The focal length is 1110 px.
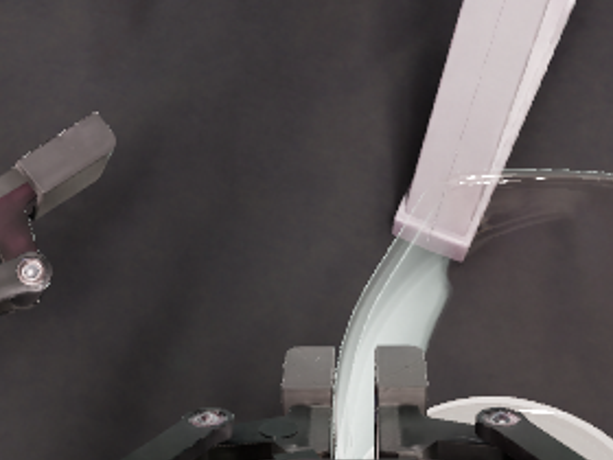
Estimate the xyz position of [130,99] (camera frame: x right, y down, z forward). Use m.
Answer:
(-0.060, -0.045, 0.386)

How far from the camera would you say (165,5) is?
408mm

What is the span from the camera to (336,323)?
0.346 m

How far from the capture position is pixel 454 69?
30.8 centimetres

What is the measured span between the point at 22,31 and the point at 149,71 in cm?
4.8

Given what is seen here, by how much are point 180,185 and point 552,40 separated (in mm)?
140

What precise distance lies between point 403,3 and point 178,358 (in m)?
0.163

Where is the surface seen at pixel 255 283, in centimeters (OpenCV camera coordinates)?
(-1.6, 1.7, 35.1)

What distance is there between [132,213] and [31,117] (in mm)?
52

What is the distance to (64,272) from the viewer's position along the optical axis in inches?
13.81

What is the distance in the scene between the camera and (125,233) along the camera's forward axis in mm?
359

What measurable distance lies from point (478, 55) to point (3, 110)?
0.554 feet

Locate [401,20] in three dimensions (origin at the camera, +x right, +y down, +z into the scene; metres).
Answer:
(0.035, -0.077, 0.409)

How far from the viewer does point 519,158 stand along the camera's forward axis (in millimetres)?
380

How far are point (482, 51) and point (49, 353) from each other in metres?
0.156

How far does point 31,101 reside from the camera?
38.3cm

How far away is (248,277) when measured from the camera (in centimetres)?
35.3

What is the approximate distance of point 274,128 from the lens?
382 mm
